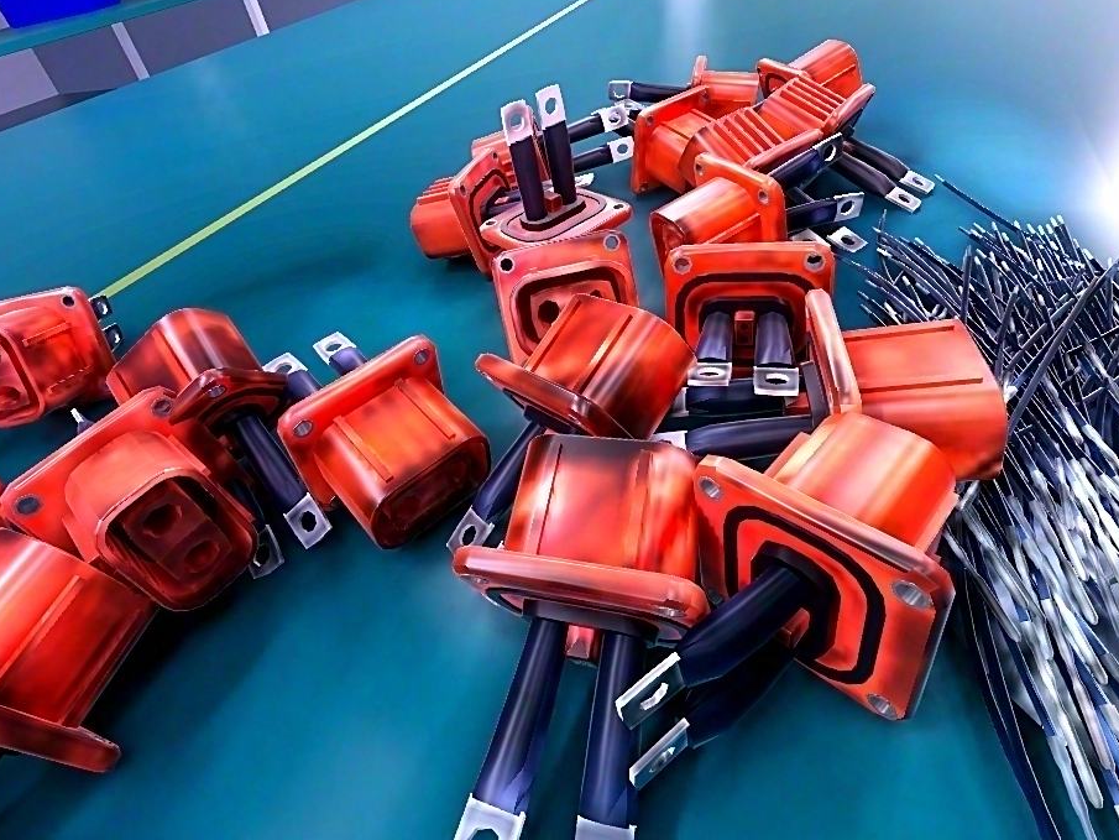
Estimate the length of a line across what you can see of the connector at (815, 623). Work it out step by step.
Physical span ≈ 4.0 cm
Endpoints: (702, 585), (932, 663)
Span in pixels = √((932 − 702)² + (663 − 585)²) = 243 px
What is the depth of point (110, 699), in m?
0.132
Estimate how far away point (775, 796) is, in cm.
9.9
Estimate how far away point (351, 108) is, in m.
0.508
